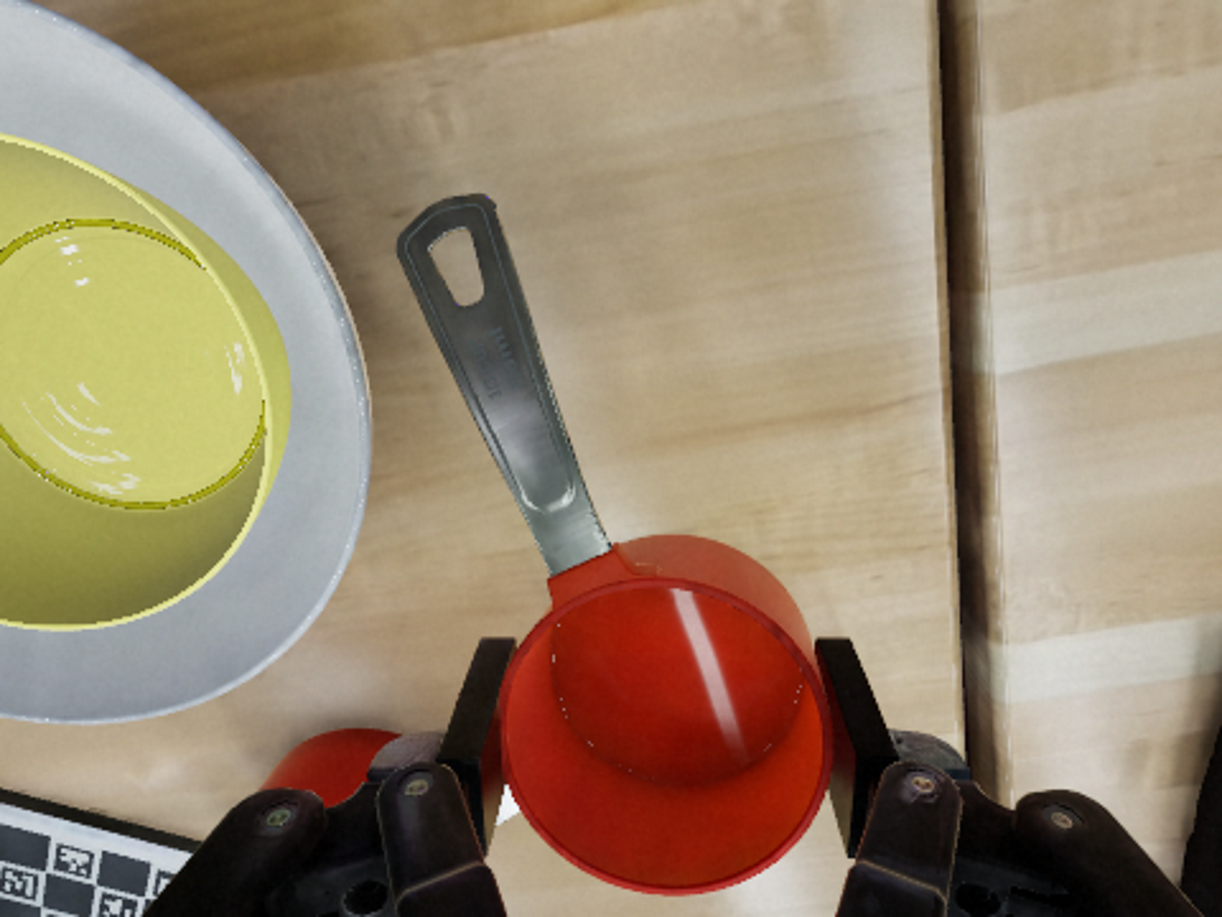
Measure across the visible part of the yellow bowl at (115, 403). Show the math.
Real span ≈ 11.9 cm
Edge pixels: (66, 152), (66, 629)
Span in the image = 629 - 152 = 477 px
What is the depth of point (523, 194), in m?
0.227
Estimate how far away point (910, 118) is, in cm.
22.1
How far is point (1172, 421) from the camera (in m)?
0.251
